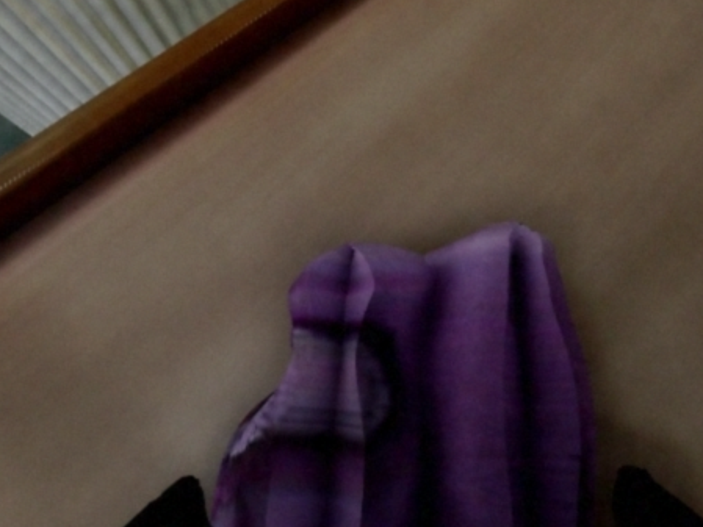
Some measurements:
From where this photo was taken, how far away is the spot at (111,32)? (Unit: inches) 10
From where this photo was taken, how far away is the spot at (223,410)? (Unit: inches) 6
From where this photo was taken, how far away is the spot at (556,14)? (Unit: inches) 7
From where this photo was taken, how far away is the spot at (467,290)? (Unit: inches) 4
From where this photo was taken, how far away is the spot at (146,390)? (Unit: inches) 6
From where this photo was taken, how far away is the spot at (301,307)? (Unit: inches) 4
